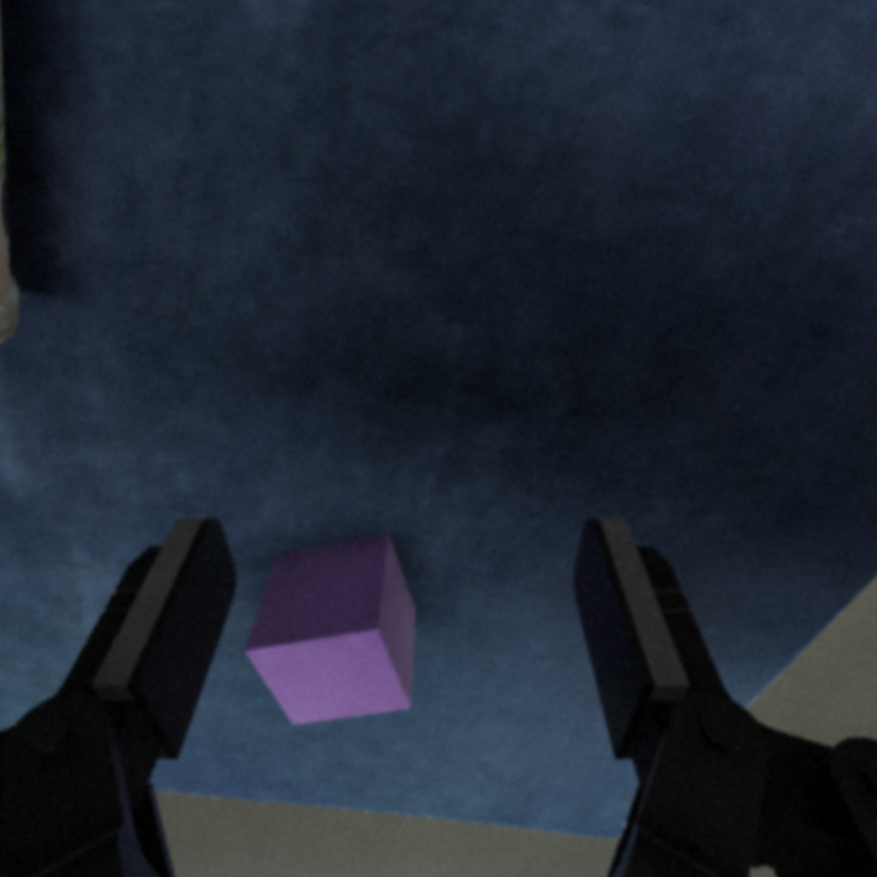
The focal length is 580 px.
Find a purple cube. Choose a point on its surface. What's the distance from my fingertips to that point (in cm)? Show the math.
Where the fingertips would meet: at (403, 545), depth ≈ 12.1 cm
Purple cube: at (325, 639), depth ≈ 20.7 cm
Forward = object depth - fingertip depth = 20.7 - 12.1 = 8.6 cm
Right of the fingertips ≈ -3.2 cm
Down from the fingertips ≈ 4.7 cm
Distance = √(forward² + right² + down²) = √(8.6² + (-3.2)² + 4.7²) = 10.3 cm
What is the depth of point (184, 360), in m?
0.199
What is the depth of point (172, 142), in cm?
16.1
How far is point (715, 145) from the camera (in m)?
0.164
